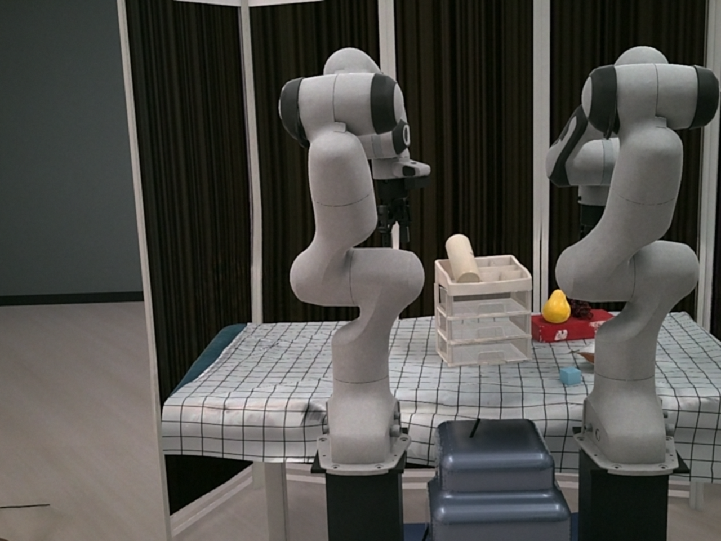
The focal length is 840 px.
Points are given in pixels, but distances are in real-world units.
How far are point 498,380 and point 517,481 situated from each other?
0.51m

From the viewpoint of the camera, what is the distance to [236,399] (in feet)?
6.35

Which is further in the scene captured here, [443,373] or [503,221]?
[503,221]

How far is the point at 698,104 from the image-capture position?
135.3 cm

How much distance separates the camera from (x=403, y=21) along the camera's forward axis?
8.667ft

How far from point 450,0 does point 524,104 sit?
0.40 metres

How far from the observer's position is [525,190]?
2.72 metres

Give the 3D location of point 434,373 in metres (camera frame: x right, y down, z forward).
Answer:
(0.181, 0.254, 2.064)

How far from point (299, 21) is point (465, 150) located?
26.80 inches

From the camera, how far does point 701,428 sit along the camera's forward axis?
1.85m

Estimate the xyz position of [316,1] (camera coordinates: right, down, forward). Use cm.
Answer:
(-14.0, -86.1, 268.8)

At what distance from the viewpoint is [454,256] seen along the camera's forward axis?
2.13 m

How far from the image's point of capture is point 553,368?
81.23 inches

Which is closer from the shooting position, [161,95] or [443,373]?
[443,373]

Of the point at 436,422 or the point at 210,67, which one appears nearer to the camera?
the point at 436,422

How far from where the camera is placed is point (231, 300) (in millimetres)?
2855

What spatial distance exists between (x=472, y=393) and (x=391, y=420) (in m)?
0.37
